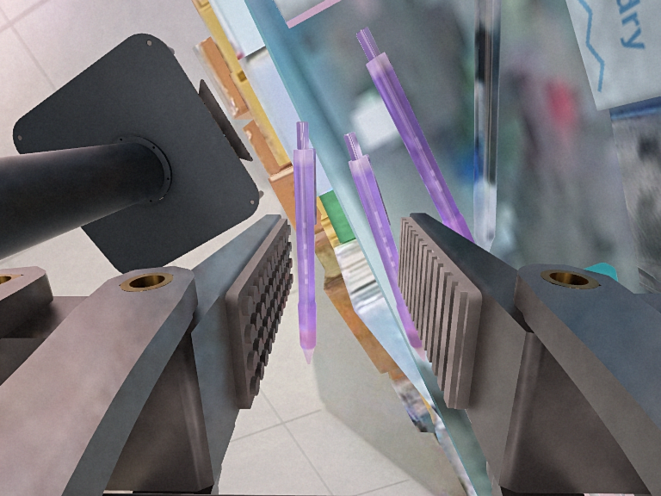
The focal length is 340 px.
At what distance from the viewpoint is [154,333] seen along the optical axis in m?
0.03

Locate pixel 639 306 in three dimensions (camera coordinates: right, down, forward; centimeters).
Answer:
(3.1, 0.6, 3.5)

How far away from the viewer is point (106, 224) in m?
1.02

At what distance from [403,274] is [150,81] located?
40.06 inches

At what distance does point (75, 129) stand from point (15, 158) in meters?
0.42

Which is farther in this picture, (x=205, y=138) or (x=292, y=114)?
(x=205, y=138)

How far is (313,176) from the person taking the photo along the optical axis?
0.18 m

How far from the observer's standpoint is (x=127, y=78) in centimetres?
88.0

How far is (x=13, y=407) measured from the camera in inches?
0.90

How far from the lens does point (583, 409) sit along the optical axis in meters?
0.04

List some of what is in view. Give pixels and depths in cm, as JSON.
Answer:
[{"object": "purple pen", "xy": [385, 249], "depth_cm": 18.6}]

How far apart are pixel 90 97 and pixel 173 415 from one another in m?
1.13

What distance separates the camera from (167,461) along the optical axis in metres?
0.04

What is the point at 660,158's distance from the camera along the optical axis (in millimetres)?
149

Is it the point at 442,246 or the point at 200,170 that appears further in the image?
the point at 200,170

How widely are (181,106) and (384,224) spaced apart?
2.974 ft

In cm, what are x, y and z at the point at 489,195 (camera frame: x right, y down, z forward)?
(8.0, -2.6, 17.3)

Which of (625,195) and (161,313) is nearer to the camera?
(161,313)
